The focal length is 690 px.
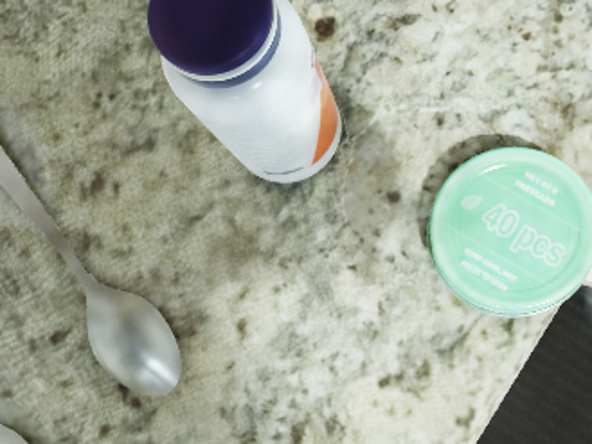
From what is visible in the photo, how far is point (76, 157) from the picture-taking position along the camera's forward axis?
0.343 meters

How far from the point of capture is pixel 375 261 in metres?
0.299

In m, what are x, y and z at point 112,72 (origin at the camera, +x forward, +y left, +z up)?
(0.349, 0.086, 0.071)

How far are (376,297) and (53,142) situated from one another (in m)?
0.172

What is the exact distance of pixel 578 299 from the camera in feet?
3.874

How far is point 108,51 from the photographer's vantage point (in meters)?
0.353

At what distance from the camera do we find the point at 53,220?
33.7cm

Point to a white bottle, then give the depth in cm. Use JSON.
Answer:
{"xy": [299, 135], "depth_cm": 27.0}

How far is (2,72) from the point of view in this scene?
1.190 ft

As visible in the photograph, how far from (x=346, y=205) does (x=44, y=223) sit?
14.1 cm

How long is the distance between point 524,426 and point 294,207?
1002mm

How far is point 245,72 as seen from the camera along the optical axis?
0.225 m

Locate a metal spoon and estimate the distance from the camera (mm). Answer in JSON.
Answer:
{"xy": [119, 320], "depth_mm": 307}

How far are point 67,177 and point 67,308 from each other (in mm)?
62

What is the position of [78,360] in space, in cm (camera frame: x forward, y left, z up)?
(32.0, 9.6, -6.3)

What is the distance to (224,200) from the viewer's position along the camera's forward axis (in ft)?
1.056
